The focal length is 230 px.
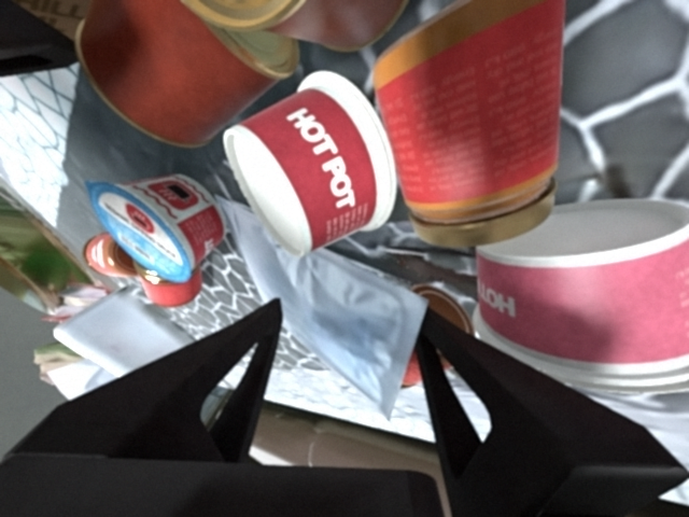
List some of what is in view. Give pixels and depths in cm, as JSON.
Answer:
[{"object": "red jar", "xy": [457, 152], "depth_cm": 6.2}, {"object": "silver foil pouch", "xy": [315, 285], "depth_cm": 13.0}, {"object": "blue lidded red cup", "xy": [160, 224], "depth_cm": 14.4}]

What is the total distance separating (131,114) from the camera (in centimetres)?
9.4

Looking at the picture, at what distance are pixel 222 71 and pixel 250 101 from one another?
0.021m

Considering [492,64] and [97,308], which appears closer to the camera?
[492,64]

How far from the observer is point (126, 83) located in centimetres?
8.4

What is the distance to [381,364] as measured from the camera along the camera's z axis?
0.438ft

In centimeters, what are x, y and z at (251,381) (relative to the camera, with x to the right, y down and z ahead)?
(-3.7, 4.9, 9.2)

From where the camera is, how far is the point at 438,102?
0.058 meters

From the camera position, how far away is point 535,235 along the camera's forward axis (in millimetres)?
90

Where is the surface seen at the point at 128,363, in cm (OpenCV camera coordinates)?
(-31.2, 15.2, 33.2)

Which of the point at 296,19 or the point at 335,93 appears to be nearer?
the point at 296,19

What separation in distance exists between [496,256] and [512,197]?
23 mm

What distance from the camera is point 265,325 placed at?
0.309 feet

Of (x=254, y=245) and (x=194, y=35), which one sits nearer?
(x=194, y=35)

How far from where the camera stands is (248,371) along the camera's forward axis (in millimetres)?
95

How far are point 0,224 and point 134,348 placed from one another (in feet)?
0.847

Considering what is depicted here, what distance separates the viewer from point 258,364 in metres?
0.096

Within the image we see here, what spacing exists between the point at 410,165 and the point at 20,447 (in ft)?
0.333
